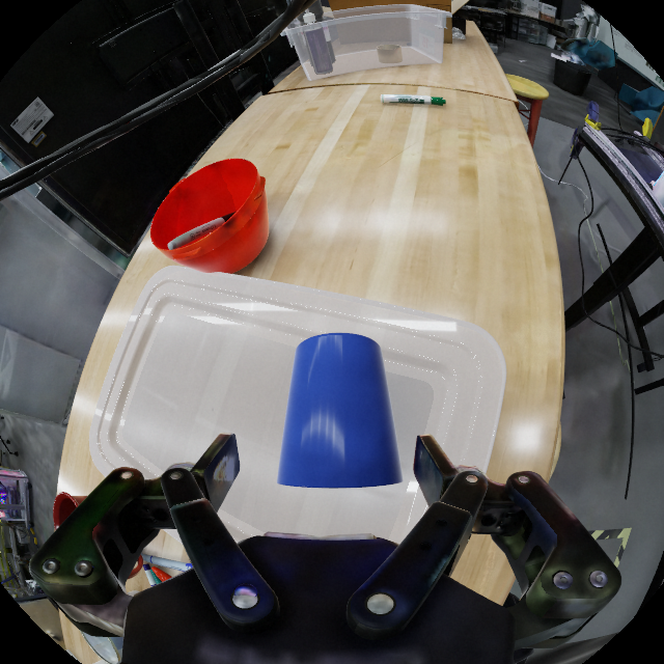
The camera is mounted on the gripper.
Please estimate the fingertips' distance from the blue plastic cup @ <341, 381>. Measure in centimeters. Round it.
4 cm

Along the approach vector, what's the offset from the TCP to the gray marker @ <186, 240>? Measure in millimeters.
121 mm

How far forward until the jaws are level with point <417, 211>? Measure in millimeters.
177 mm

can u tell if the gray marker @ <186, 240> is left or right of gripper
Left

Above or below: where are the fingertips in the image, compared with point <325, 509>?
Above

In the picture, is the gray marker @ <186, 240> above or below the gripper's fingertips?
Above

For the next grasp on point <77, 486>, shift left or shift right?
Left

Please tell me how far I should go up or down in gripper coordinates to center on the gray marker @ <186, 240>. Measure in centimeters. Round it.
Up 13 cm

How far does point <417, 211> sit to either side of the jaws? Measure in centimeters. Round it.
Right 10 cm

